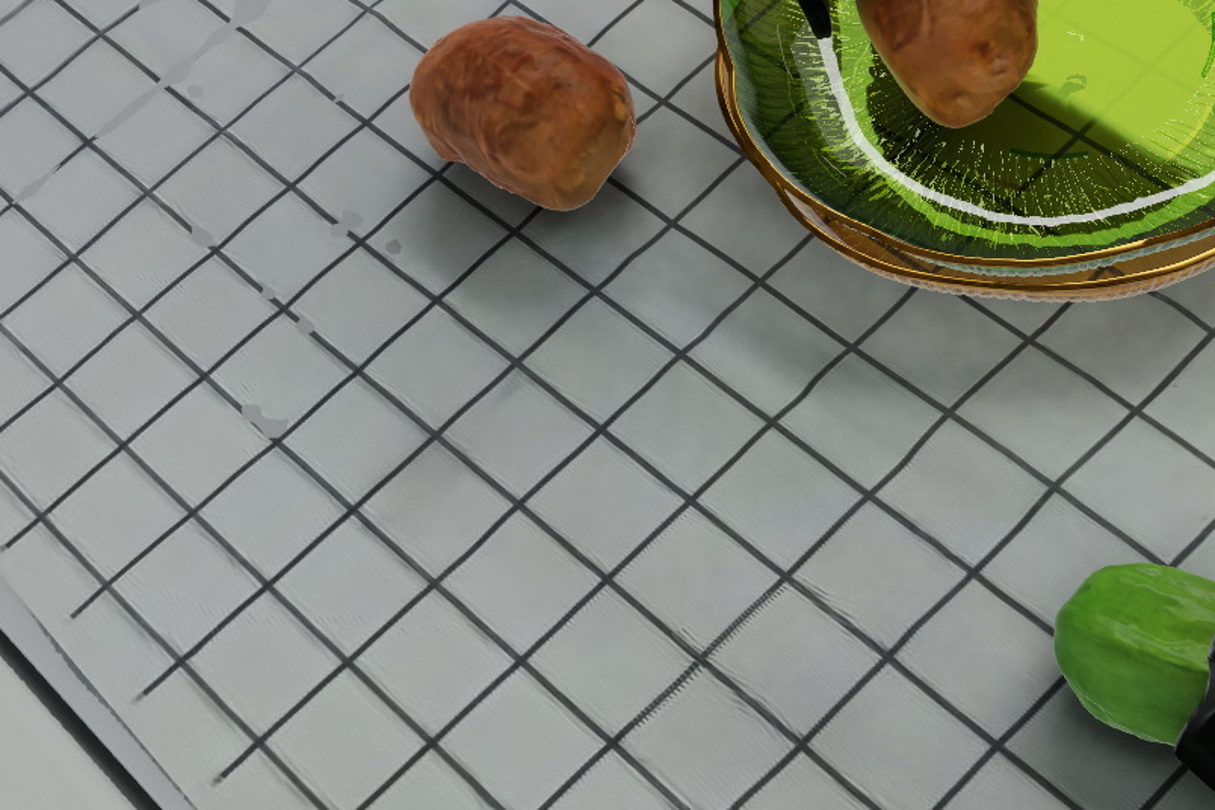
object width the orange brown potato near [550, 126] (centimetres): 8.4
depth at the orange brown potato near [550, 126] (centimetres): 72.6
